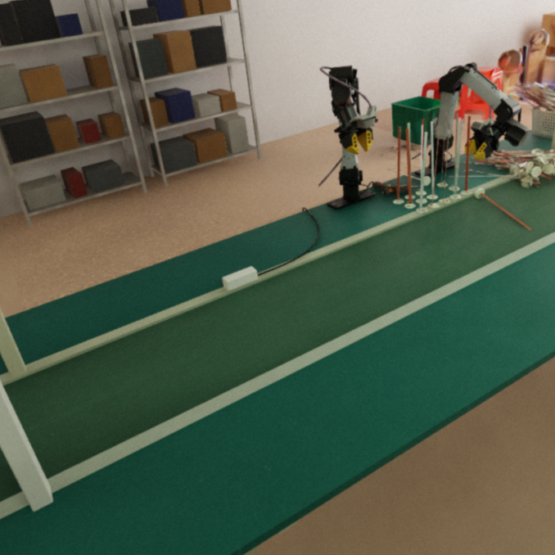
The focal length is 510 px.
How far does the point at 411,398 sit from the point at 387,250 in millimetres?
669

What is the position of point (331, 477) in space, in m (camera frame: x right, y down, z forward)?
(0.098, 0.362, 0.953)

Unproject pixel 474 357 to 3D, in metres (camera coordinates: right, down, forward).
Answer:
(0.447, 0.179, 1.180)

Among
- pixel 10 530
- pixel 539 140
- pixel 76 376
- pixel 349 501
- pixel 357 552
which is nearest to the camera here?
pixel 10 530

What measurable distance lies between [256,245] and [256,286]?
0.252 meters

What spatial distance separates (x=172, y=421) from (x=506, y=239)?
1178 mm

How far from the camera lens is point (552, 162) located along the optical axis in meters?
2.001

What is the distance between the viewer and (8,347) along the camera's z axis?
4.115ft

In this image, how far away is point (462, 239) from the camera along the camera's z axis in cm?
166.9

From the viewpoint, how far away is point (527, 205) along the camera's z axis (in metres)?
1.830

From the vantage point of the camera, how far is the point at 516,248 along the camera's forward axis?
1583 millimetres

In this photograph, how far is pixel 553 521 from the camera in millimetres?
1603

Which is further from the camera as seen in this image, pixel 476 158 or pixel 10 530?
pixel 476 158

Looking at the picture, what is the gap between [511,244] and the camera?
1608 millimetres

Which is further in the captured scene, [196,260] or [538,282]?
[196,260]

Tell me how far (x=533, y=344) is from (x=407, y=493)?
786 mm

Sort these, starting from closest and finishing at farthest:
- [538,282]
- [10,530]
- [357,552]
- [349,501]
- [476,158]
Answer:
[10,530]
[538,282]
[357,552]
[349,501]
[476,158]

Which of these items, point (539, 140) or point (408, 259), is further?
point (539, 140)

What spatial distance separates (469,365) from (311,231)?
2.684 feet

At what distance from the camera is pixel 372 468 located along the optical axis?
0.971 meters

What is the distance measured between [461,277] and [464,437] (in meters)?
0.723

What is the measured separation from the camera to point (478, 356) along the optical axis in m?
1.181

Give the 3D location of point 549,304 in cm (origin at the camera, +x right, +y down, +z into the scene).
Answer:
(69.0, 6.6, 131.3)
